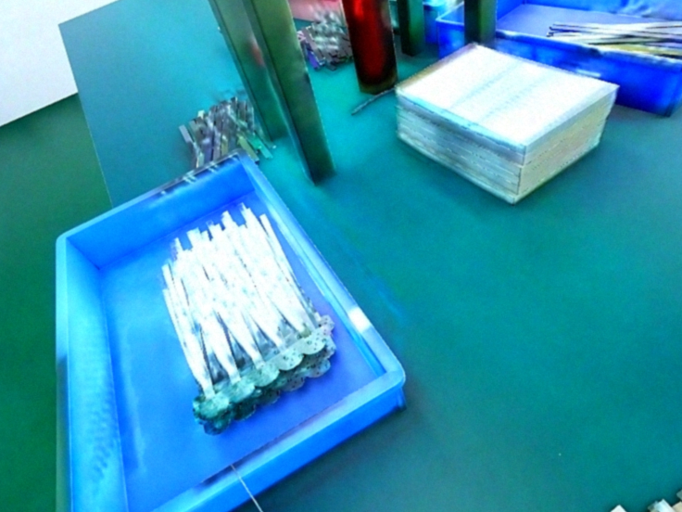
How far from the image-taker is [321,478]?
370 millimetres

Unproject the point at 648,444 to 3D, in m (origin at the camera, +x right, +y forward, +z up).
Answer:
(0.249, 0.332, -0.153)

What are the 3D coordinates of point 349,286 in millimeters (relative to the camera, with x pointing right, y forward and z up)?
(11, 504, -37)

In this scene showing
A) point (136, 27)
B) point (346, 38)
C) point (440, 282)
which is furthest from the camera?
point (136, 27)

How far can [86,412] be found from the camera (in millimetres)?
408

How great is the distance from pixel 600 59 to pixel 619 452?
1.740ft

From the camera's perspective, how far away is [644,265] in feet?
1.423

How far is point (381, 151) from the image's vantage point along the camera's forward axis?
66.7cm

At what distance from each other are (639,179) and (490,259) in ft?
0.728

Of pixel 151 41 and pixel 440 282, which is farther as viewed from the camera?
pixel 151 41

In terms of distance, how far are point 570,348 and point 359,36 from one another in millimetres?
599

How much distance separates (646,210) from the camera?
47.9cm

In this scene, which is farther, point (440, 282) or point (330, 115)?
point (330, 115)

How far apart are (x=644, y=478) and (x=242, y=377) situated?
0.346 metres

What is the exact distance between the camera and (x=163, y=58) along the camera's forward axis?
1196mm

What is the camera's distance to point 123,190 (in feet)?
2.522

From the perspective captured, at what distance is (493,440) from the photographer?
35.9cm
